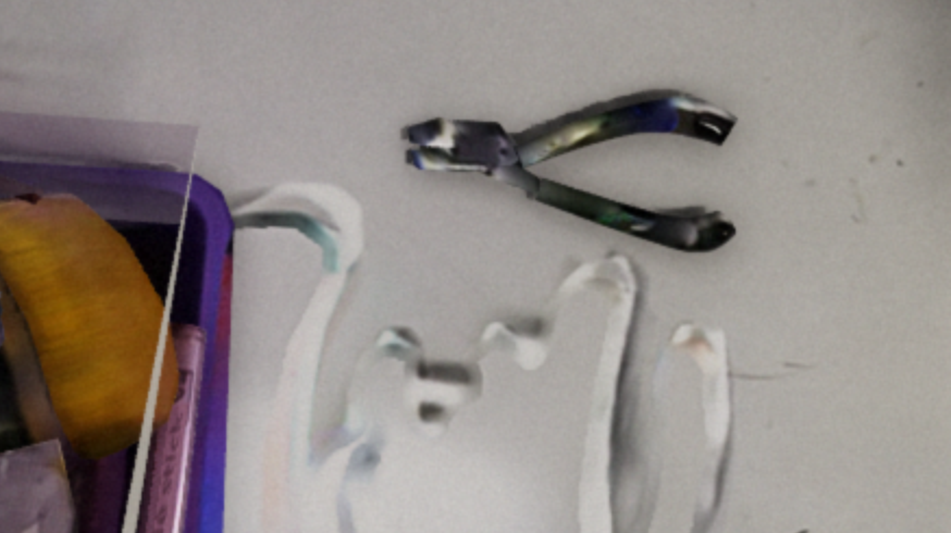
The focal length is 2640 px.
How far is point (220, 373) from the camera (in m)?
0.838
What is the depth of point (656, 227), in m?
0.865
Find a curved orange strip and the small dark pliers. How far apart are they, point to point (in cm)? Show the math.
Curved orange strip: pixel (101, 349), depth ≈ 82.3 cm
Small dark pliers: pixel (473, 138), depth ≈ 87.3 cm
Difference across the image ≈ 13.7 cm
Depth difference = 87.3 - 82.3 = 5.0 cm
Distance = √(difference across the image² + depth difference²) = √(13.7² + 5.0²) = 14.6 cm
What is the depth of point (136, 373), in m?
0.819
